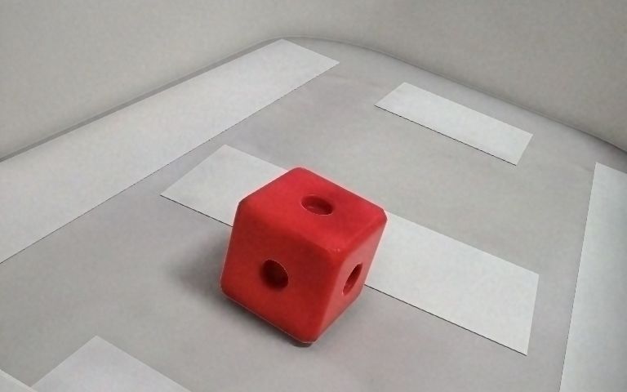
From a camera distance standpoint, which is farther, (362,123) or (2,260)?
(362,123)

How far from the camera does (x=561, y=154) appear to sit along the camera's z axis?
36.0cm

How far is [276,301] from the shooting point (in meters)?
0.19

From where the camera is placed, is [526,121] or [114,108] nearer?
[114,108]

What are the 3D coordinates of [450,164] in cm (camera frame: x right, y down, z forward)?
(6.2, -1.4, 31.8)

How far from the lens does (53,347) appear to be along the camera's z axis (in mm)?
174

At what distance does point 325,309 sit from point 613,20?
274mm

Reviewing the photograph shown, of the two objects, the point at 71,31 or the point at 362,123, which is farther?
the point at 362,123

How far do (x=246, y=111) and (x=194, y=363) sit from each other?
0.15 metres

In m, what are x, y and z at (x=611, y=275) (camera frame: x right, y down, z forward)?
(0.115, 0.031, 0.269)

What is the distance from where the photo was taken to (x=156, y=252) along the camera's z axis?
215 mm

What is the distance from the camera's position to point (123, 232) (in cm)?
21.9

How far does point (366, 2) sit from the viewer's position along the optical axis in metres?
0.42

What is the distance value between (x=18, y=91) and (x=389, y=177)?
14.6cm

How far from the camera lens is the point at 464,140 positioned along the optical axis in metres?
0.34

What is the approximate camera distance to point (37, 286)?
19.0 centimetres

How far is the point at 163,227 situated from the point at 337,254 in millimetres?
72
